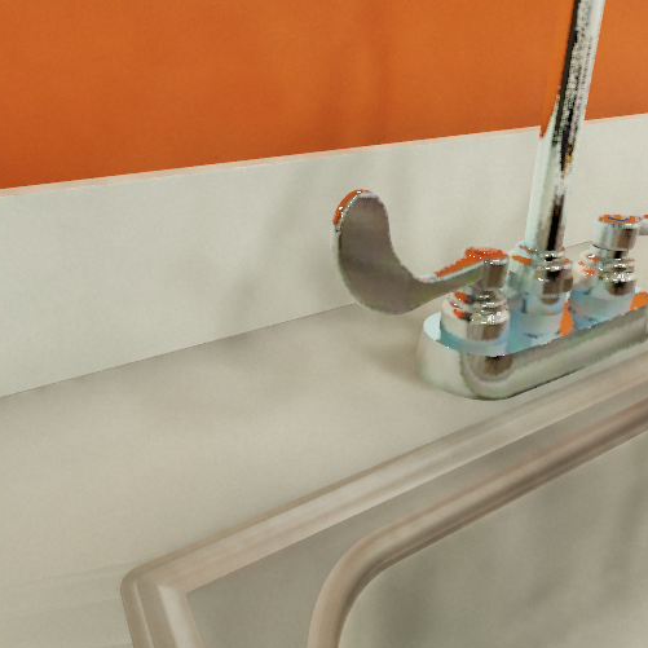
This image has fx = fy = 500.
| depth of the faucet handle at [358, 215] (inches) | 7.0 |
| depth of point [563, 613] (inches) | 10.7 |
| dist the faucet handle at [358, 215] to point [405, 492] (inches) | 4.1 |
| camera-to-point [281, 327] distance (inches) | 12.5 |
